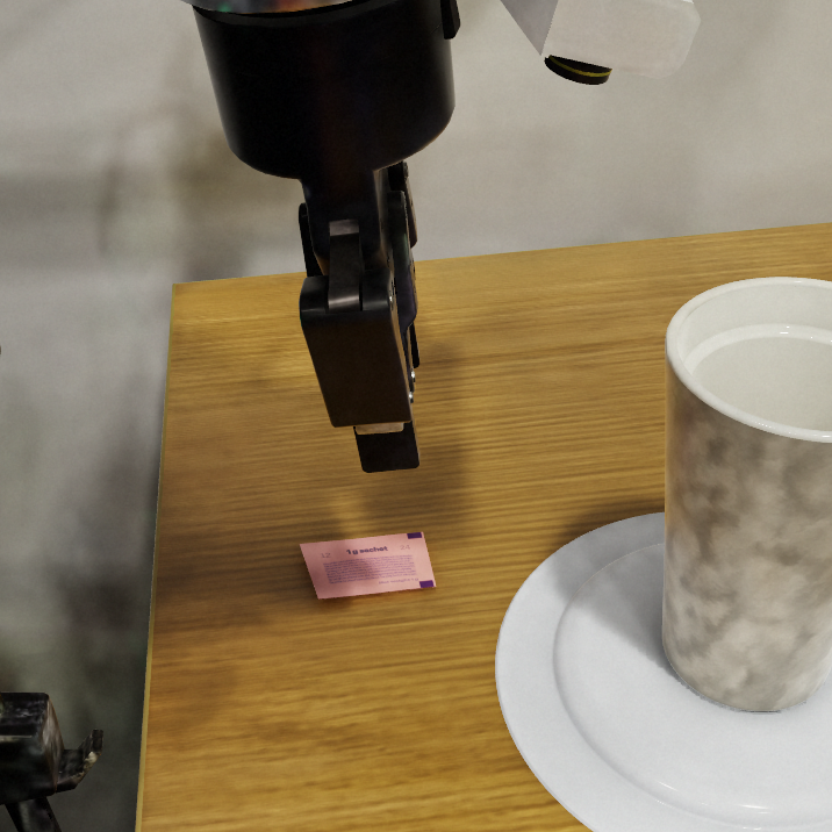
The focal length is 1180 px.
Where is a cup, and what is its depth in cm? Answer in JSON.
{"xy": [759, 599], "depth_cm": 40.0}
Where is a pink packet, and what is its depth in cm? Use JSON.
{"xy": [404, 553], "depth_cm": 53.0}
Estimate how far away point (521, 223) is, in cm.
75.2
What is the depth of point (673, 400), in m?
0.38
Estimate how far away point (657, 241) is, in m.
0.74
